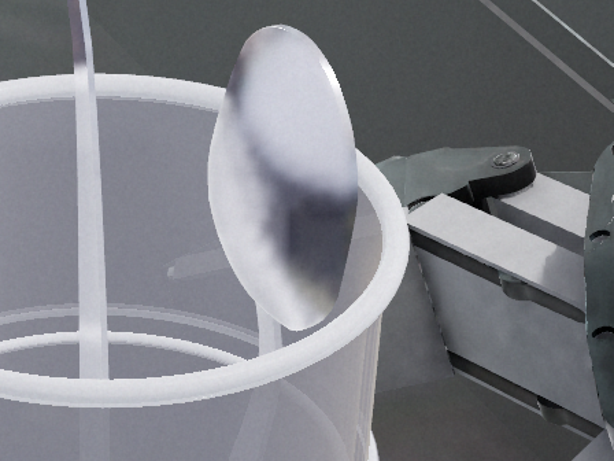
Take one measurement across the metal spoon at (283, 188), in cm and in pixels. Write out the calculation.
Actual size ≈ 4.0 cm
Endpoints: (283, 24), (283, 325)
Size in pixels = 325 − 24 = 301 px
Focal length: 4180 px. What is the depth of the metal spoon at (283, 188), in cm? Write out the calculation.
Depth = focal length × actual size / size in pixels = 4180 × 4.0 / 301 = 55.5 cm
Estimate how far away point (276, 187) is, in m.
0.510
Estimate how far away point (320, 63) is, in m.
0.505
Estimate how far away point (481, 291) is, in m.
0.606
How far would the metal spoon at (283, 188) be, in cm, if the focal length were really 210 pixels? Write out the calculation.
Depth = focal length × actual size / size in pixels = 210 × 4.0 / 301 = 2.8 cm
